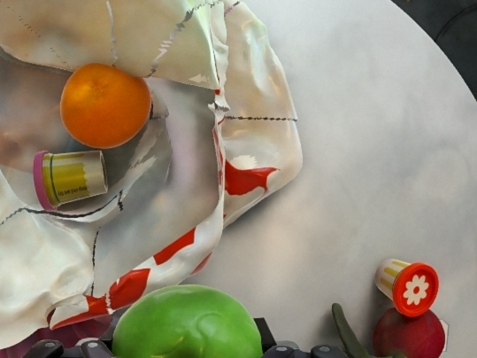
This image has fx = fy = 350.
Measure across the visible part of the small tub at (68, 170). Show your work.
True span ~ 4.0 cm
Edge pixels: (70, 152), (78, 199)
Span in the image = sqrt((78 - 70)**2 + (199 - 152)**2) = 48 px
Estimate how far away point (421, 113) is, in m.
0.310
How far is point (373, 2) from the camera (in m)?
0.296
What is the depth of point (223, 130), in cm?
28.2
